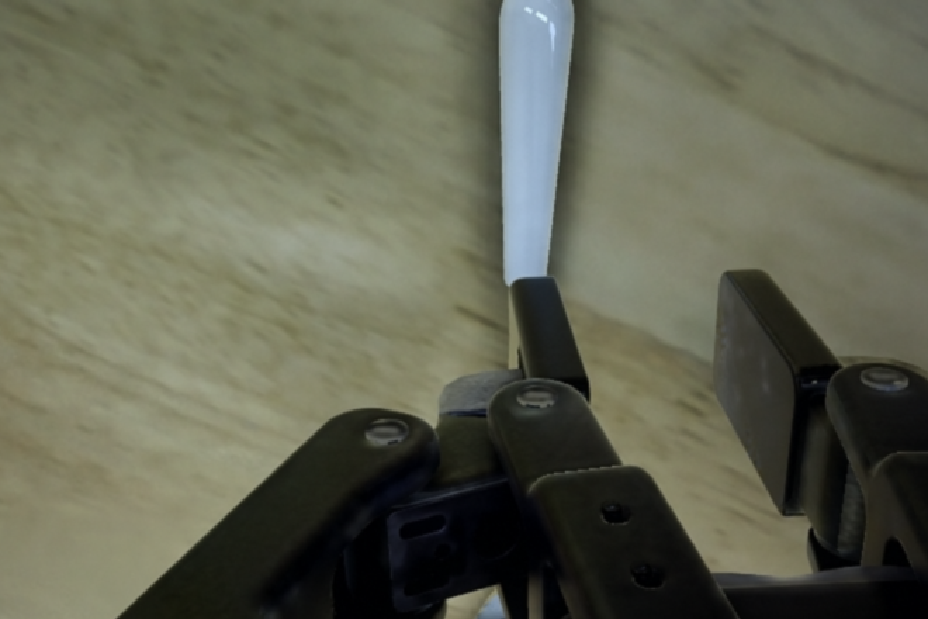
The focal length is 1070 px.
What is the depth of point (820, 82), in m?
0.207
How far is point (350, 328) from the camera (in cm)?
23.0
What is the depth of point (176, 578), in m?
0.098
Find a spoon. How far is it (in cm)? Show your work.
Location: (537, 124)
Edges: (501, 143), (560, 143)
Size in pixels = 560 - 501 = 59 px
Actual size ≈ 1.1 cm
Depth = focal length * actual size / size in pixels = 1070 * 1.1 / 59 = 19.9 cm
